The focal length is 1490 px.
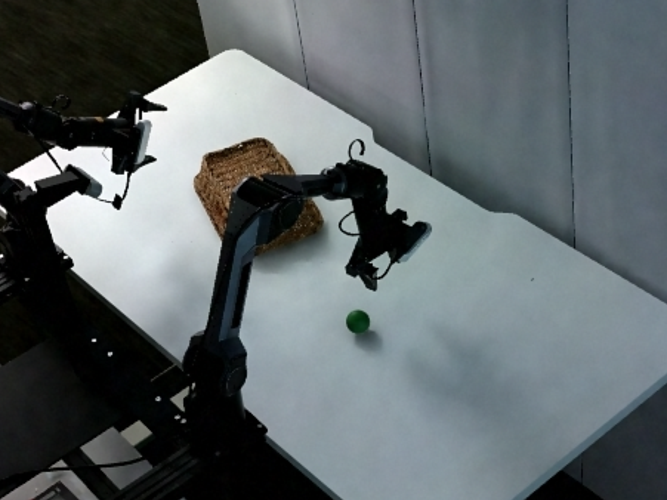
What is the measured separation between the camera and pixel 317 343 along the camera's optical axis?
8.890ft

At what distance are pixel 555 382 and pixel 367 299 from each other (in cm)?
40.7

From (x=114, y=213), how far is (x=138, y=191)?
78 millimetres

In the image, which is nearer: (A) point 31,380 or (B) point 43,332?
(A) point 31,380

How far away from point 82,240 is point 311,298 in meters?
0.53

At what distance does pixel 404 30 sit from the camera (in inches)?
115.36

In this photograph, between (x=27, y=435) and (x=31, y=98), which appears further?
(x=31, y=98)

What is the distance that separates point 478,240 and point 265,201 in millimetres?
667

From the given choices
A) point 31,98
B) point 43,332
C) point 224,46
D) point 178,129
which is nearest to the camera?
point 178,129

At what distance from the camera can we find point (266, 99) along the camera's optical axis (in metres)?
3.30

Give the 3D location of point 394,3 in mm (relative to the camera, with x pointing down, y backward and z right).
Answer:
(-482, -2910, 119)

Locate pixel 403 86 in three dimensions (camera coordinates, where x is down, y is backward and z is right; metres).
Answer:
(-0.334, -3.040, 0.142)

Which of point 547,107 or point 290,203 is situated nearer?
point 290,203

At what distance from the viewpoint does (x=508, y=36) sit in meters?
2.68

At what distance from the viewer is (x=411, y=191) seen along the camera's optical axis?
9.838 feet

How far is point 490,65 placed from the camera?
9.076 feet

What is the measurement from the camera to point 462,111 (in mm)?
2919

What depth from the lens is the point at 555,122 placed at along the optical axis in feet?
8.86

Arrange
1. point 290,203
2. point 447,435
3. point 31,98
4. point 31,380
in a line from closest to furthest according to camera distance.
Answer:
point 290,203 < point 447,435 < point 31,380 < point 31,98

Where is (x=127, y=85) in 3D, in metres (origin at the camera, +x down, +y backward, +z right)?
(-0.527, -4.749, -0.657)

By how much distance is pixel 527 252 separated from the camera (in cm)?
282.2

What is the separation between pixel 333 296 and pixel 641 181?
24.01 inches

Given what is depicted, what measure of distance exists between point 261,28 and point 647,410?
1213mm
